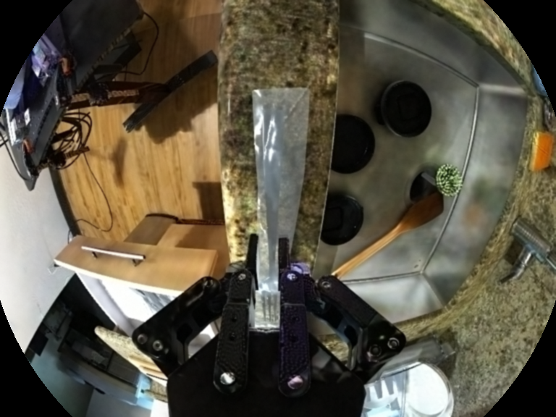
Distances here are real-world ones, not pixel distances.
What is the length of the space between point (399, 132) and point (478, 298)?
1.678 feet

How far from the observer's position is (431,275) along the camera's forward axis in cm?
42.0

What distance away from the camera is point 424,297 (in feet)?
1.281

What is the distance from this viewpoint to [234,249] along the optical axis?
19.8 centimetres

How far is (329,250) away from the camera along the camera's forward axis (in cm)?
40.8

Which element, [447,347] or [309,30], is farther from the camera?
[447,347]

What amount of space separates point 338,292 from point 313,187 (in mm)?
96

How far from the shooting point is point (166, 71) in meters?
0.750

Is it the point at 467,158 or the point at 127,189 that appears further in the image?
the point at 127,189

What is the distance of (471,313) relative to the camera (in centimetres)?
32.5

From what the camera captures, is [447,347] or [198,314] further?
[447,347]

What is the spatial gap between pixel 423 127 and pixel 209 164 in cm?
97.0

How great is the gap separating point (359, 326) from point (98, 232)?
6.262ft

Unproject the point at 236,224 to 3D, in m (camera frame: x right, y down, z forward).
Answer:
(-0.038, 0.015, 0.183)

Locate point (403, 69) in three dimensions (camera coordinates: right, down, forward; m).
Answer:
(0.211, -0.233, 0.236)

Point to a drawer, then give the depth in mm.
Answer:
(129, 262), 334 mm

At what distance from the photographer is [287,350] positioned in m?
0.065

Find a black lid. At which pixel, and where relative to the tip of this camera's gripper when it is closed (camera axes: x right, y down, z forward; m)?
(402, 107), offset (0.212, -0.194, 0.111)

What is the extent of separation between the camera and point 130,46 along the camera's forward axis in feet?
1.719
